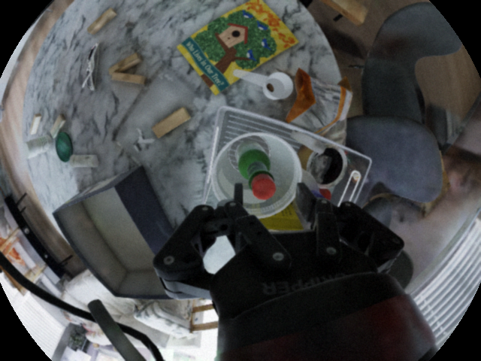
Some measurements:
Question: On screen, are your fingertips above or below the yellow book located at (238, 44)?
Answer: In the picture, the fingertips are below the yellow book located at (238, 44).

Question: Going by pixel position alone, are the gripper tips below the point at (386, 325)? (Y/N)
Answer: N.

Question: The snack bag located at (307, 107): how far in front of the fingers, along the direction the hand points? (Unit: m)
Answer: Looks like 0.147m.

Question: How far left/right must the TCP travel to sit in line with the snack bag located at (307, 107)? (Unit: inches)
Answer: Close to 3.5in right.

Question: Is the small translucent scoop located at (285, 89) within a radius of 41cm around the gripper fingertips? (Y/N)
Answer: Y.

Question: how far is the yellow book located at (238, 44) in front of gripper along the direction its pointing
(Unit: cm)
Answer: Estimated 18.8cm.

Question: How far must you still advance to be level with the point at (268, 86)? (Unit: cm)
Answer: Roughly 18.4cm ahead of the tips.

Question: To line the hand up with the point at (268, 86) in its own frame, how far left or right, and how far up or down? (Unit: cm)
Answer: Shift 2.7cm right and 11.7cm up.

